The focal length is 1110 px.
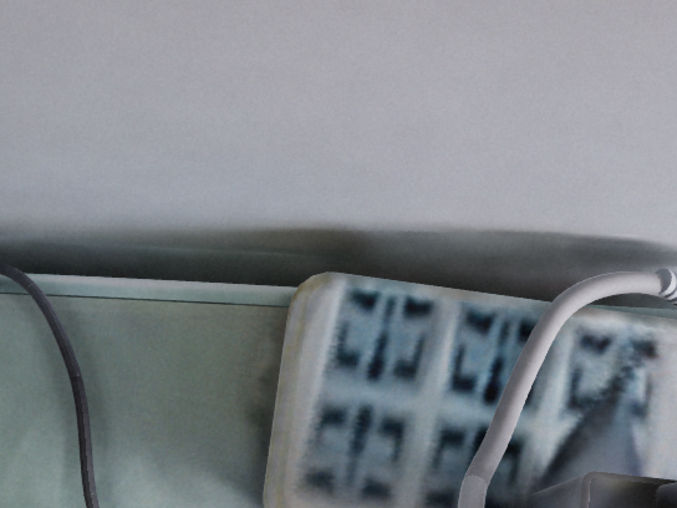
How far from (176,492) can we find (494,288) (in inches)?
6.27

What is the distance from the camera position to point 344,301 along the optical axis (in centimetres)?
37.6

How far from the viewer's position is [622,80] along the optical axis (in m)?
0.28

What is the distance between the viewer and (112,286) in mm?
409

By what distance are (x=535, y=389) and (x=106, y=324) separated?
0.15 m

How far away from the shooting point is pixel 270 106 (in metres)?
0.30

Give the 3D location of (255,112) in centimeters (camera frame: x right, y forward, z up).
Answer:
(-2.3, 30.9, 3.8)

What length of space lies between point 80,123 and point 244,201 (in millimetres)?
71

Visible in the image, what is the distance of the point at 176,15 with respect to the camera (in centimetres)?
26.1

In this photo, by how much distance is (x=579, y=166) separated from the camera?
33.7cm

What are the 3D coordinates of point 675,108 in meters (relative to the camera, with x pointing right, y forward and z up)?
(0.091, 0.299, 0.039)

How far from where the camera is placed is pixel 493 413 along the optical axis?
0.37 meters

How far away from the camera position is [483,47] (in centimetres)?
27.1

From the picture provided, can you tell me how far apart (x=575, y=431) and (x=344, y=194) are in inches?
4.38

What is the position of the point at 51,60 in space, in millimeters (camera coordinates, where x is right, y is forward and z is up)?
(-71, 284, 48)

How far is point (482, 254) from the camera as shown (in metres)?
0.42

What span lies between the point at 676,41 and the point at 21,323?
0.813ft

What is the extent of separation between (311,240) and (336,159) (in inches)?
3.00
